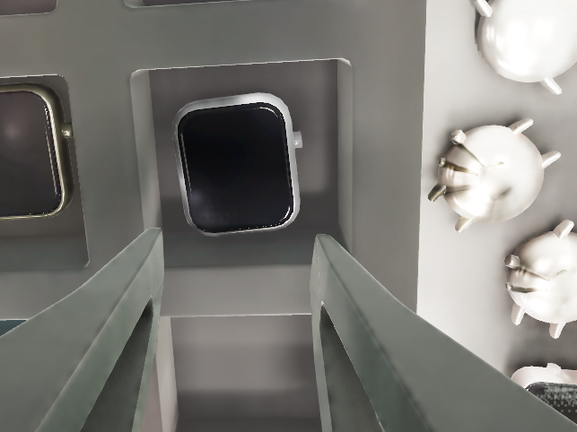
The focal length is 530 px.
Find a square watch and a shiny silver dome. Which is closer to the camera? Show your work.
Square watch: at (21, 166), depth ≈ 16.7 cm
Shiny silver dome: at (535, 36), depth ≈ 19.6 cm
Depths: 16.7 < 19.6
Answer: square watch
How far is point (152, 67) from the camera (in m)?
0.143
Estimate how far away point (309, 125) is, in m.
0.171
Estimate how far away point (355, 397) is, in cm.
9.5
